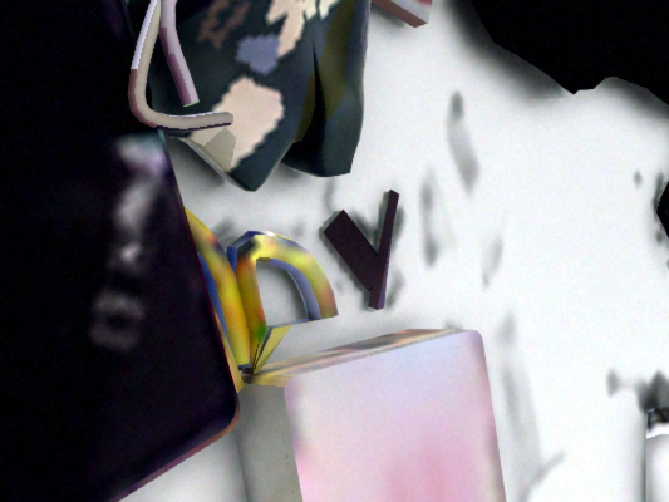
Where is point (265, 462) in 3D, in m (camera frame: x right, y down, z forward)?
(-0.020, 0.061, 0.236)

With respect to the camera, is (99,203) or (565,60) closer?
(99,203)

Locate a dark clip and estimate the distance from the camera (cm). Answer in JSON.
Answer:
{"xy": [364, 267], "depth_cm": 27.4}

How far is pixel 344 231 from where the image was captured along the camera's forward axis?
0.883 feet

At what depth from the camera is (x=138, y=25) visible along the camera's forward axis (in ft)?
0.68

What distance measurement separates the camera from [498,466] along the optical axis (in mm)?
273

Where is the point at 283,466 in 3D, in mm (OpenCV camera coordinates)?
(-14, 60, 229)

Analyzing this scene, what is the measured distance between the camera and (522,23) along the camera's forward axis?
0.31 meters

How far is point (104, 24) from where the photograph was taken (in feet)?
0.65

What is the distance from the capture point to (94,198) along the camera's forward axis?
0.20m

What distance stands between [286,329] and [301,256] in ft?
0.07

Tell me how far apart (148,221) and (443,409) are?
0.11m

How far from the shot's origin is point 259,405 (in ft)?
0.76

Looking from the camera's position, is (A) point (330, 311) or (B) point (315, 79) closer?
(B) point (315, 79)

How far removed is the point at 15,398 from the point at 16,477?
0.74 inches

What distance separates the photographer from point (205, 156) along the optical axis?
0.750 ft

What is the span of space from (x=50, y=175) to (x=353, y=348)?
11.2 cm

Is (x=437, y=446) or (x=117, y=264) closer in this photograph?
(x=117, y=264)
